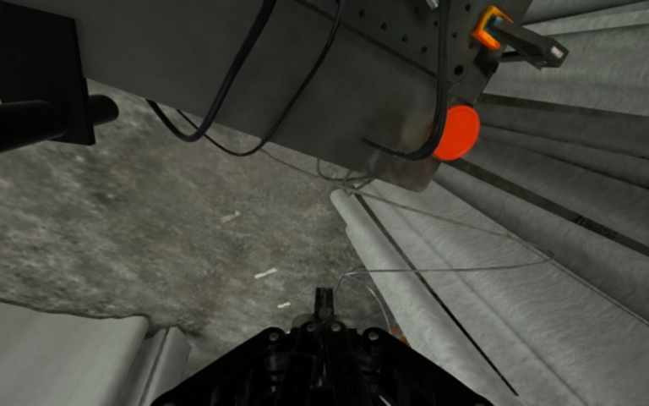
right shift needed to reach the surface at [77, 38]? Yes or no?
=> no
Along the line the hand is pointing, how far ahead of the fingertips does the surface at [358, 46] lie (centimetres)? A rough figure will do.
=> 14 centimetres ahead.
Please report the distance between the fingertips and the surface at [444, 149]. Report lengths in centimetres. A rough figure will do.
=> Something like 26 centimetres.
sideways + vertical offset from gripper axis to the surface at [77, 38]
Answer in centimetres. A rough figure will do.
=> You'd move 21 centimetres left and 19 centimetres up.
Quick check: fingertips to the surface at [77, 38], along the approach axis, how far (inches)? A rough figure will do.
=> That'd be 3 inches.
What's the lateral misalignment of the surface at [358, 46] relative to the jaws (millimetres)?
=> Should be 36 millimetres right.
